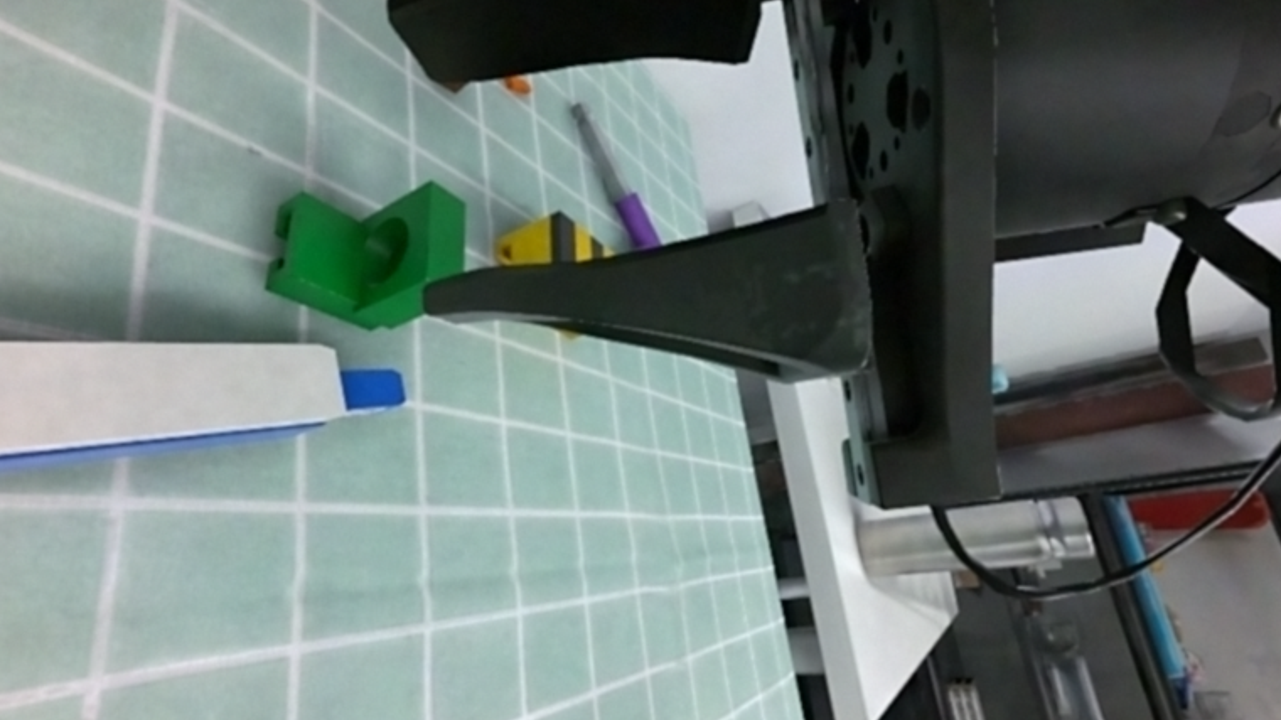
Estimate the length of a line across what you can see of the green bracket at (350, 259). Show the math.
Physical size ~ 6.1 cm
Opposite edges: (268, 266), (464, 251)
Size in the image = sqrt((464 - 268)**2 + (266 - 251)**2) = 197 px
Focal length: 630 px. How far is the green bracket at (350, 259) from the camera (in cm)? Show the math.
Depth = focal length * physical size / size in the image = 630 * 6.1 / 197 = 19.5 cm
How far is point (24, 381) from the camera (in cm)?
11.6
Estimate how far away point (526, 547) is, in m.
0.27
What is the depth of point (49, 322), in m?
0.15
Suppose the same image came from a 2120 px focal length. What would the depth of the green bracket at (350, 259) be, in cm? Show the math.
Depth = focal length * physical size / size in the image = 2120 * 6.1 / 197 = 65.6 cm
